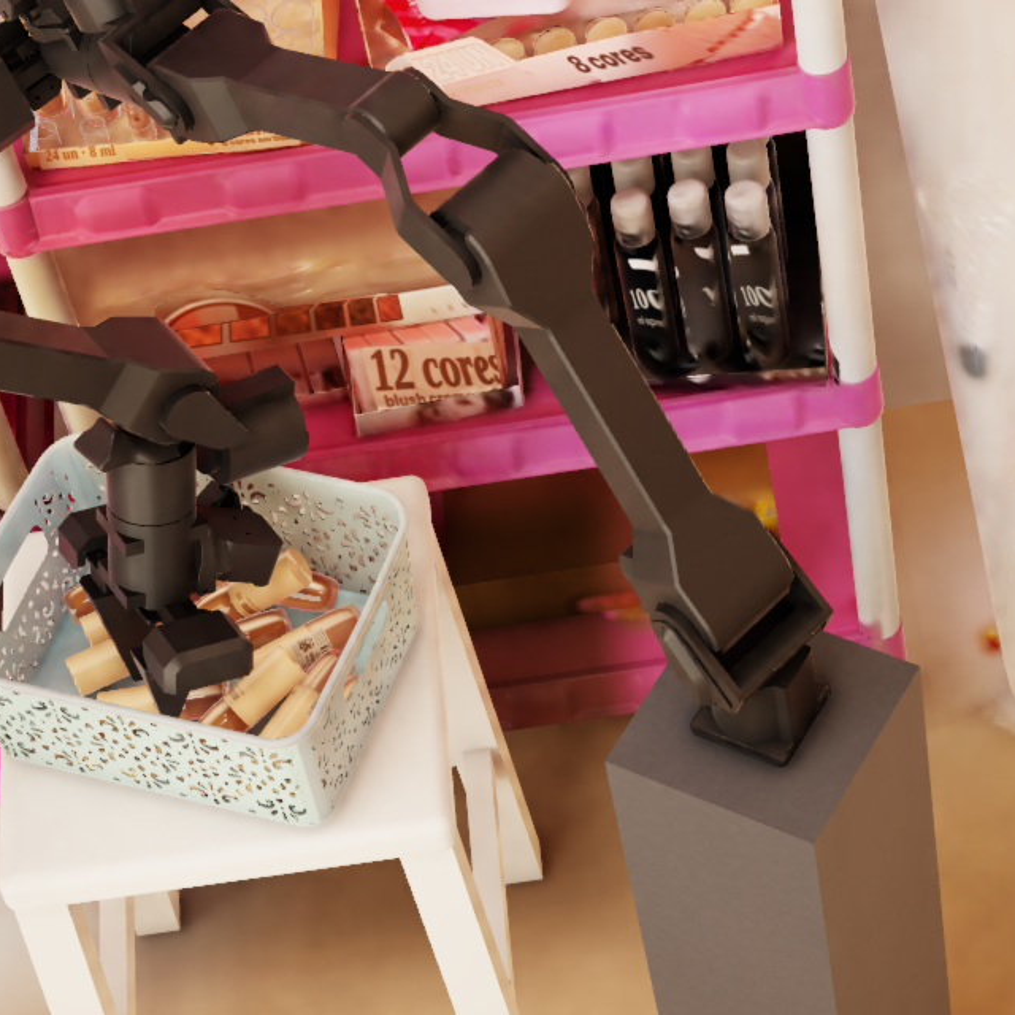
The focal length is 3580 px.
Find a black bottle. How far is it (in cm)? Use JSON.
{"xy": [752, 259], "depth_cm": 247.4}
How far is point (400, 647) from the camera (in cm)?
236.0
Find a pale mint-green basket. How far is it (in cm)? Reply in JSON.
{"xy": [392, 573], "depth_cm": 230.5}
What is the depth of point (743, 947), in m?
2.230
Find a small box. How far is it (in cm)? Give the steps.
Pixel: (398, 360)
Endpoints: (352, 374), (497, 348)
Span in the image = √((497 − 352)² + (374 − 348)²) = 147 px
True span ≈ 10.5 cm
Distance from the camera = focal length × true span / span in the image = 3580 × 10.5 / 147 = 255.7 cm
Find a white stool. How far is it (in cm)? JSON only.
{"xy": [145, 865], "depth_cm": 231.2}
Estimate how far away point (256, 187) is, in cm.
235.5
